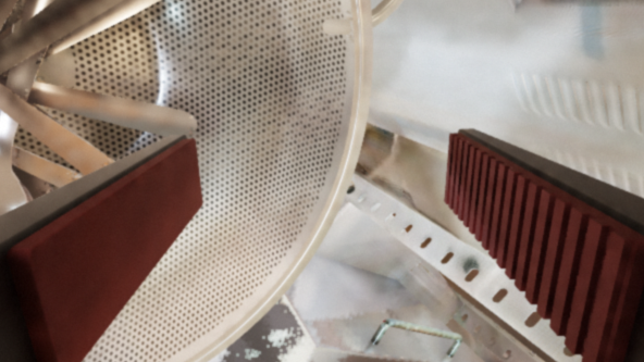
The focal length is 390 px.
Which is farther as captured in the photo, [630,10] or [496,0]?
[496,0]

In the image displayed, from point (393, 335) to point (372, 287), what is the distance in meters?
0.092

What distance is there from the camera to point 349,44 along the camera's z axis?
151 millimetres

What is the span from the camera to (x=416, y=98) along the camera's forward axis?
0.586m

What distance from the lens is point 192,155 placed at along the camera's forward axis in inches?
4.36

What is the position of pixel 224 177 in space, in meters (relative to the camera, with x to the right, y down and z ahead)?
(-0.055, -0.002, 0.219)

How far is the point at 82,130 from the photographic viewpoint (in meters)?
0.209

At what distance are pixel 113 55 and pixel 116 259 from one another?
0.169 metres

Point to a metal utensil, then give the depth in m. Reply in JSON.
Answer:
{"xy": [87, 5], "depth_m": 0.159}

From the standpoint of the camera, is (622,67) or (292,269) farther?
(622,67)

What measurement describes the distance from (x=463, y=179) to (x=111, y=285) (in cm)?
8.4

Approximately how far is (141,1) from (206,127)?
0.232 feet

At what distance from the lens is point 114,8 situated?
0.167 metres

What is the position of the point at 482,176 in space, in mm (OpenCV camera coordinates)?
(37, -1, 91)

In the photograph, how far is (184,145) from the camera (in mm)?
105

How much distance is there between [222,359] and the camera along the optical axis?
33.2 cm

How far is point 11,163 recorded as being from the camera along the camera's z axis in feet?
0.549

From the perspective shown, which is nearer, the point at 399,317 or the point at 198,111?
the point at 198,111
